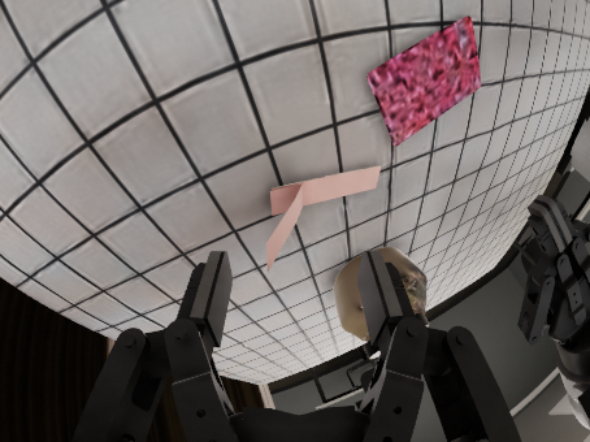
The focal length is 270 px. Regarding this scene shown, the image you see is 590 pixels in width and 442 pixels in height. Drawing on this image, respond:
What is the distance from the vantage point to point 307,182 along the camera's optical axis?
0.155 metres

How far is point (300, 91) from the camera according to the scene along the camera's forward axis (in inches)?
4.58

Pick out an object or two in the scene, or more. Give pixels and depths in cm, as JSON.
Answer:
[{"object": "pink paper strip", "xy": [311, 194], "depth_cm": 16.3}, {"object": "pink patterned card", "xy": [438, 72], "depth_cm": 12.5}]

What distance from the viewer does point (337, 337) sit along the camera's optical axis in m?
0.434

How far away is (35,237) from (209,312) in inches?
5.07

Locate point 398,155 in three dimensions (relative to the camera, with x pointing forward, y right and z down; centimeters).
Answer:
(16.9, 6.9, -4.4)

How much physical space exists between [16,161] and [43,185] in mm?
20

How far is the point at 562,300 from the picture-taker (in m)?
0.125

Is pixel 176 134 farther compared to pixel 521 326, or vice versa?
pixel 521 326

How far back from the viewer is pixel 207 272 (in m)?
0.102

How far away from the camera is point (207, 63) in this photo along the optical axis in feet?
0.302

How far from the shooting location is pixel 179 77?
3.63 inches

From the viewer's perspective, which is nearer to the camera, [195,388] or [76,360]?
[195,388]

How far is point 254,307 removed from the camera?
248 millimetres

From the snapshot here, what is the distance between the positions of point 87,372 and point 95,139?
67.9 cm

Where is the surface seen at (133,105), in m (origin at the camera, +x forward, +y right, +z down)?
(0.092, -0.068, -0.049)

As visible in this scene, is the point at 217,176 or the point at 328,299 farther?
the point at 328,299

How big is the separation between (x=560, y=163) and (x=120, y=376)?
61.8cm
